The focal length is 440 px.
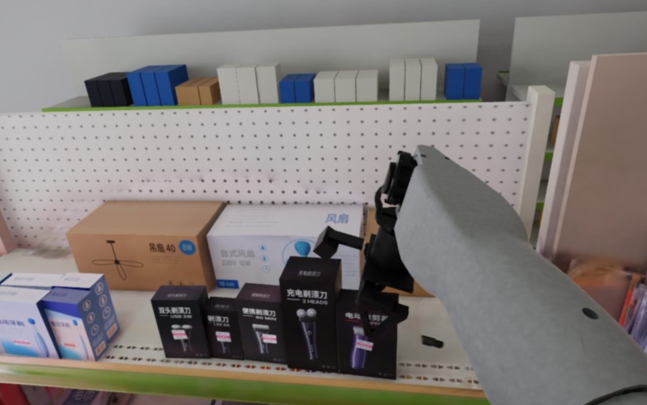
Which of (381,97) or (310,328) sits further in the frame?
(381,97)

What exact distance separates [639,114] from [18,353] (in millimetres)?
1068

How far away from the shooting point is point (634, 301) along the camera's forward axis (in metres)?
0.747

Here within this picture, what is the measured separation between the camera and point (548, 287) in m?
0.312

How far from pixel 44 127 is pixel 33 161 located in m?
0.097

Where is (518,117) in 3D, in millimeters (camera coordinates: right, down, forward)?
(354, -155, 795)

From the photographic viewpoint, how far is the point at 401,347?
733 millimetres

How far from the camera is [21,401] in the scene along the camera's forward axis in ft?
2.978

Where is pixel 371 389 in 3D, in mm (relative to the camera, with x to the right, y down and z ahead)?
(71, 279, 660)

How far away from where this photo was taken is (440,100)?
2136 mm

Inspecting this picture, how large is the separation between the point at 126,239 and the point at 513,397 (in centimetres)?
76.7

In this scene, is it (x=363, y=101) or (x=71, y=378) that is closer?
(x=71, y=378)

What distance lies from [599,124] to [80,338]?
0.876 m

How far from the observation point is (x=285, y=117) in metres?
0.854

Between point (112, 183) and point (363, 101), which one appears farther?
point (363, 101)

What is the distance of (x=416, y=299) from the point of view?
2.751 ft

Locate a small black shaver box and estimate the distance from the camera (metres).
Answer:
(229,330), 0.704 metres

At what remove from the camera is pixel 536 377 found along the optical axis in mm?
273
